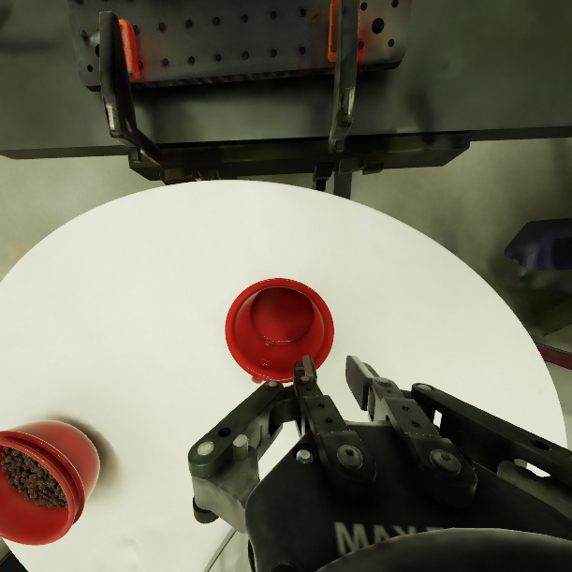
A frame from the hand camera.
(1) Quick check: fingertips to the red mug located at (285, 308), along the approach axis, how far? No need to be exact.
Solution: Roughly 4 inches.
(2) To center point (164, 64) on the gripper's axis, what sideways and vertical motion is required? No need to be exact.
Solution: Shift it 6 inches left and 11 inches up.
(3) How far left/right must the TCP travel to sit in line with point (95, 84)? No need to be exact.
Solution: 9 inches left, more or less.
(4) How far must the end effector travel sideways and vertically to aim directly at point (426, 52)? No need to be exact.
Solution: I'd say 4 inches right and 11 inches up.
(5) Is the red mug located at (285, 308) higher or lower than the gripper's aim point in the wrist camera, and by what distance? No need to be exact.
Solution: That's 1 inch up, gripper frame.
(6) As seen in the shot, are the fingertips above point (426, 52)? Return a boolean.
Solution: False.
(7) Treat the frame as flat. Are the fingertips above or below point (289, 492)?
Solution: In the frame, the fingertips are above point (289, 492).
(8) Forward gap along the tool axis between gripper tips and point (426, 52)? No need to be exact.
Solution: That'd be 5 inches.
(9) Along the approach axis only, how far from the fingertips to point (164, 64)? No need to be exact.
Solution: Around 4 inches forward.
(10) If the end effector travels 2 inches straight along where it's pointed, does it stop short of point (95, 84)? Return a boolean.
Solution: True
